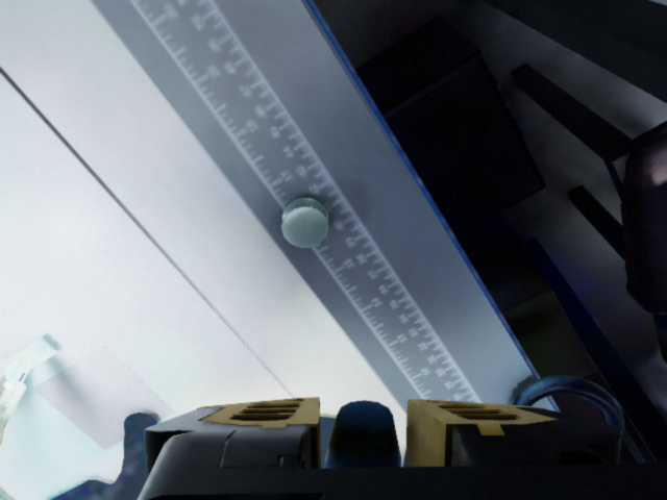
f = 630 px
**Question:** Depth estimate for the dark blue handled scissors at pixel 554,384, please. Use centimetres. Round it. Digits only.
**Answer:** 31

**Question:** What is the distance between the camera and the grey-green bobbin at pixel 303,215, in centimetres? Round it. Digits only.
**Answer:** 26

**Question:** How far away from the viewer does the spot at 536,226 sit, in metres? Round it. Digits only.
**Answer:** 1.09

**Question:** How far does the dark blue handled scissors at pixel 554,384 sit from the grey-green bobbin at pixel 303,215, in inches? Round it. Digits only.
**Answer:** 6

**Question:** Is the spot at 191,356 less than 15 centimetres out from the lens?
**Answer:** no

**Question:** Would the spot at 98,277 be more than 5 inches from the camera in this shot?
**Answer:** yes

